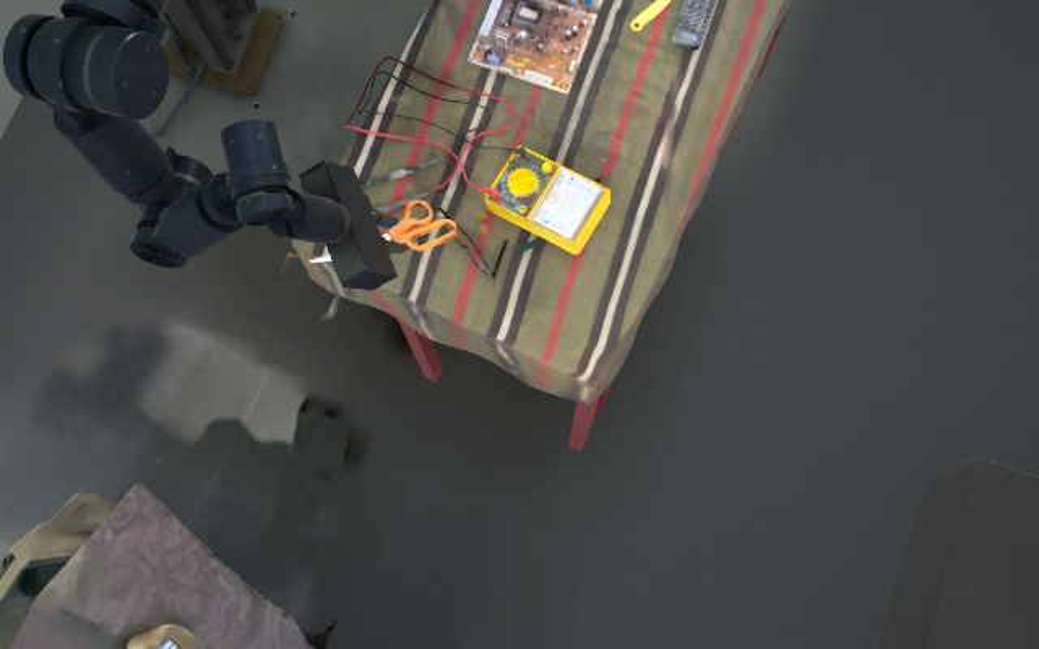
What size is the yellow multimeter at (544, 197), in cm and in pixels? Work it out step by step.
True size ≈ 16.1 cm
Opposite edges: (498, 174), (597, 224)
Size in pixels = √((597 − 498)² + (224 − 174)²) = 111 px
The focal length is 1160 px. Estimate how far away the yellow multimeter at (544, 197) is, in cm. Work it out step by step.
Depth = focal length × true size ÷ size in pixels = 1160 × 16.1 ÷ 111 = 168.3 cm
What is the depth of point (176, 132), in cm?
212.4
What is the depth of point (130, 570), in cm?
196.9
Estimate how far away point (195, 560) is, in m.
1.971
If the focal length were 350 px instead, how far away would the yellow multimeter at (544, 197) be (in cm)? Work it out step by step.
Depth = focal length × true size ÷ size in pixels = 350 × 16.1 ÷ 111 = 50.8 cm
